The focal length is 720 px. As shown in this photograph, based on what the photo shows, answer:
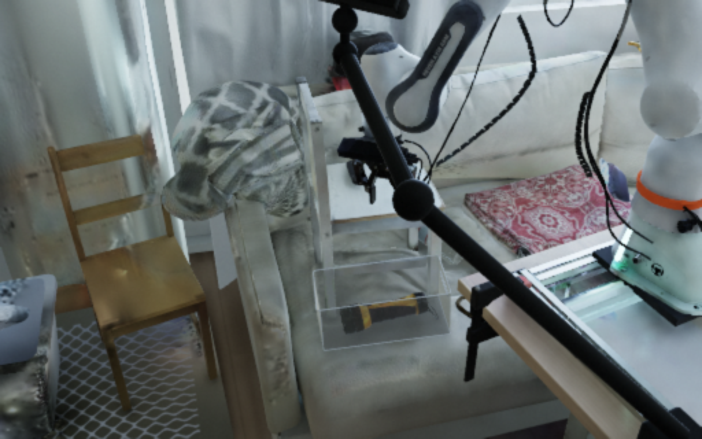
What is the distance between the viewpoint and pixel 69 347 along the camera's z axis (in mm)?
2235

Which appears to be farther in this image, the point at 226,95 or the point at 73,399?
the point at 73,399

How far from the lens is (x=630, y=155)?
2275mm

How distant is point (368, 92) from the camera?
0.976 metres

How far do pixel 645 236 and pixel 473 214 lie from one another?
0.817 meters

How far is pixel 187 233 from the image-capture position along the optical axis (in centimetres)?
260.2

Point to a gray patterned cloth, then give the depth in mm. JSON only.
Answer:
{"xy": [254, 161], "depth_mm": 1831}

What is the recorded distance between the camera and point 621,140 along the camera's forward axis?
226.1 cm

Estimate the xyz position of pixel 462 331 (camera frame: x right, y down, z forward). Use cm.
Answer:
(25.9, 25.9, 166.3)

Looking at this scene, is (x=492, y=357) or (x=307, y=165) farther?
(x=307, y=165)

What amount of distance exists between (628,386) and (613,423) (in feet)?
0.569

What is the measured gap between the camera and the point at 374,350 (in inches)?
64.33

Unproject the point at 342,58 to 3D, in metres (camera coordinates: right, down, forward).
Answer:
(-0.013, -0.230, 1.028)

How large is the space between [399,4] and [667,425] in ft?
2.148

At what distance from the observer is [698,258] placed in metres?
1.184

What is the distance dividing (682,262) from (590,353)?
382 millimetres

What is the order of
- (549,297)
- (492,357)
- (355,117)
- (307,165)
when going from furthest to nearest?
1. (355,117)
2. (307,165)
3. (492,357)
4. (549,297)

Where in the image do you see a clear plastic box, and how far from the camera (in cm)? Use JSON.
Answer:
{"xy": [427, 309], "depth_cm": 159.9}

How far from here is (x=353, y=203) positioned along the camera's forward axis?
1690 mm

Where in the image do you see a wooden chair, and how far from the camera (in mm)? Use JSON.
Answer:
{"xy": [122, 284], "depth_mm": 1972}

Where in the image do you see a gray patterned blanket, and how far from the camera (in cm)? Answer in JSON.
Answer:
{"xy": [229, 99], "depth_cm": 190.6}
